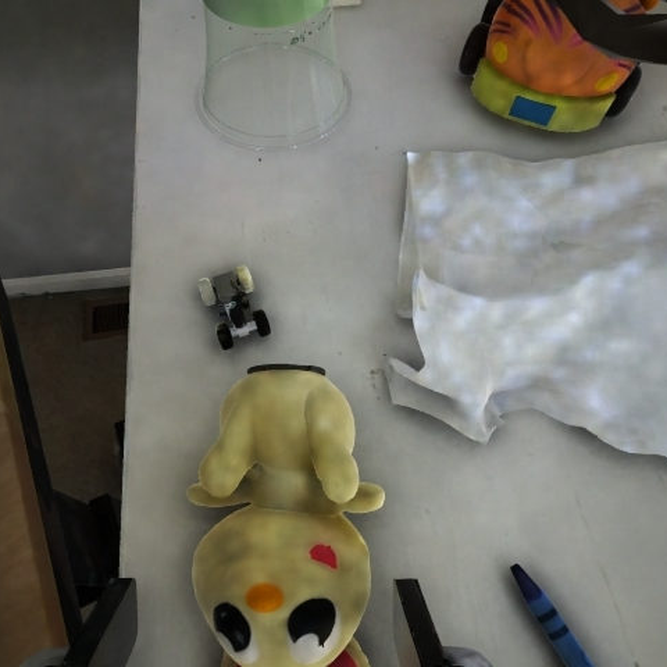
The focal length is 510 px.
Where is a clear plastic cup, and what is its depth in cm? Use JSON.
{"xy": [268, 74], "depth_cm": 26.2}
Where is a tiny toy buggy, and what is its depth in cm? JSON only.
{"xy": [228, 293], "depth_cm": 23.7}
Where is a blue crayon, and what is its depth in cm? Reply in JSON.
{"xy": [521, 577], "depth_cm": 18.7}
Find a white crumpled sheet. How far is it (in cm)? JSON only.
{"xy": [539, 267], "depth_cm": 24.7}
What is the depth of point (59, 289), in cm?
149.6
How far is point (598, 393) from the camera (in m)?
0.22
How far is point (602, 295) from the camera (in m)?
0.23
